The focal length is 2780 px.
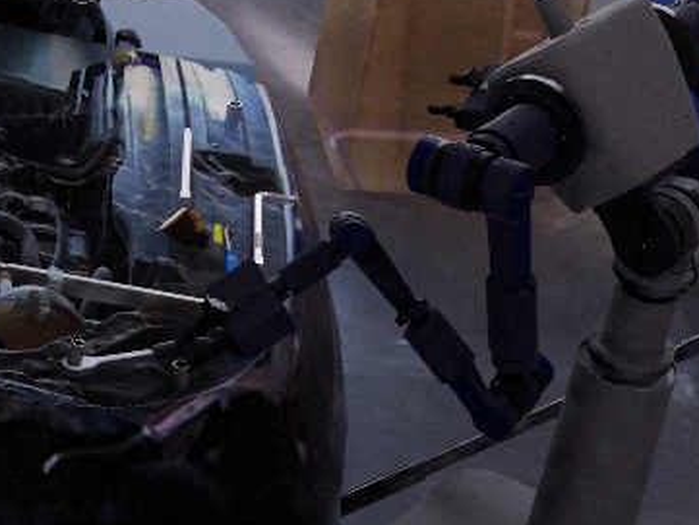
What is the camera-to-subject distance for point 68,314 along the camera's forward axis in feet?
13.689

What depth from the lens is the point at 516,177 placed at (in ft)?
12.623

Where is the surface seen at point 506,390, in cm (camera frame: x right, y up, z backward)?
(22.9, -18.7, -407.5)

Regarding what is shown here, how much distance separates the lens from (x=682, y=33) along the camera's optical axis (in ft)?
14.192

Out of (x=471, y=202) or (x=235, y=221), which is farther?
(x=235, y=221)

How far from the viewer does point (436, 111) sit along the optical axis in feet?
15.958

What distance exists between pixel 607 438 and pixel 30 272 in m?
0.934

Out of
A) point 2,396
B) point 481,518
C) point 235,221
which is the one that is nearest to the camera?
point 2,396

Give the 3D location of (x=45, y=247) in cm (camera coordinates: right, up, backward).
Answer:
(-48.8, 2.5, -446.7)

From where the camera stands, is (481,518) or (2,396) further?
(481,518)

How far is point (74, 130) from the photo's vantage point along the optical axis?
185.91 inches

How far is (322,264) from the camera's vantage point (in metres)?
3.966

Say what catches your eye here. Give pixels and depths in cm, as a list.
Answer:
- silver extension bar [186, 157]: 455.5 cm
- long silver pipe [90, 285]: 423.6 cm
- thin dark rod [450, 456]: 485.6 cm
- thick engine hose [28, 250]: 437.0 cm

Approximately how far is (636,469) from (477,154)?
747 millimetres

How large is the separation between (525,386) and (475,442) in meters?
0.775

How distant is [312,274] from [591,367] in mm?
599

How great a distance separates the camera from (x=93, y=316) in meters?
4.311

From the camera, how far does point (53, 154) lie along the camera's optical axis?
4.693 meters
